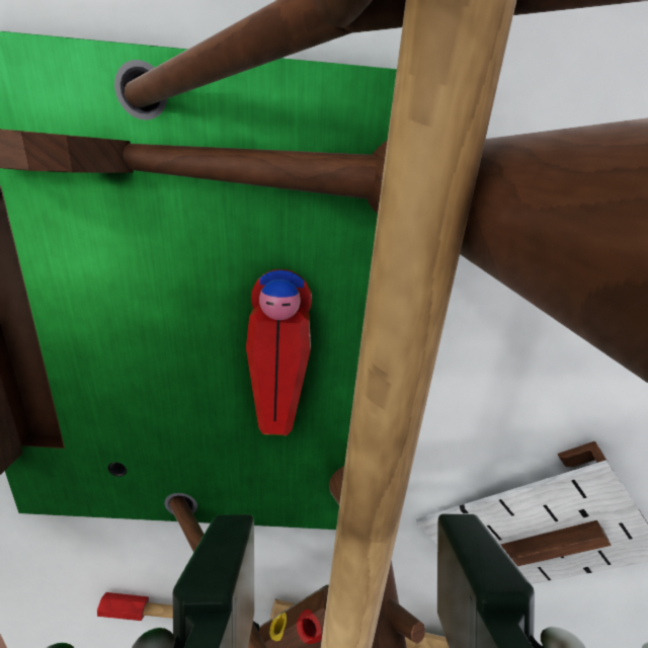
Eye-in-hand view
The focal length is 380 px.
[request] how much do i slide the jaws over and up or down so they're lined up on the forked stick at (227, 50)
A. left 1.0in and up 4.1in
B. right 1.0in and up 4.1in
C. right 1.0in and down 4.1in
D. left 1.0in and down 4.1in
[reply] A
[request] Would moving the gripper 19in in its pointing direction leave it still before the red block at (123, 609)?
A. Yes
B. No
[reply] B
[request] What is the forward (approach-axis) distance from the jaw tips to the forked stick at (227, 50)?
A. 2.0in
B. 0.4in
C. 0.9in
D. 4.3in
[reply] C
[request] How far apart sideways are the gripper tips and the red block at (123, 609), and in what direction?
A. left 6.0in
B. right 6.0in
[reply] A
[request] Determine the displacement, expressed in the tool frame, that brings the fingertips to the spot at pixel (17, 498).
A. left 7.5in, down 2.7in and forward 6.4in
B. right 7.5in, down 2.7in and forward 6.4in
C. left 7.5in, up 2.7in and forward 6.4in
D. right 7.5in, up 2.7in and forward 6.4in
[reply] A
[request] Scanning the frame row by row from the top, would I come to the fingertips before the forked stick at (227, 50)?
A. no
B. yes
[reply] A
